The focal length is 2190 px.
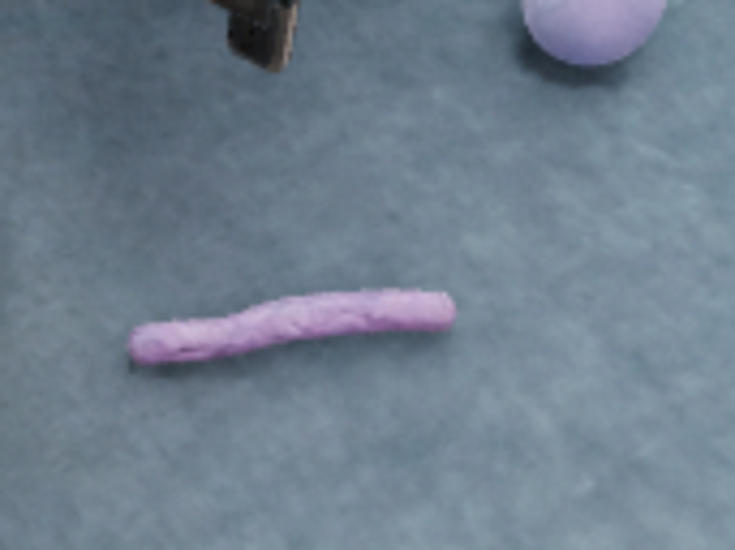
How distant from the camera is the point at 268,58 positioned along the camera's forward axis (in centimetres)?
77.4

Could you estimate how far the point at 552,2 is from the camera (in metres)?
0.930

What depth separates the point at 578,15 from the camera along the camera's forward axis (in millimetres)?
926

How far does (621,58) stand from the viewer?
955 millimetres

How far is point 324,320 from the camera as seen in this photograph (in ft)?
2.778

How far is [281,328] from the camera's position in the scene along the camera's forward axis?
0.842 metres
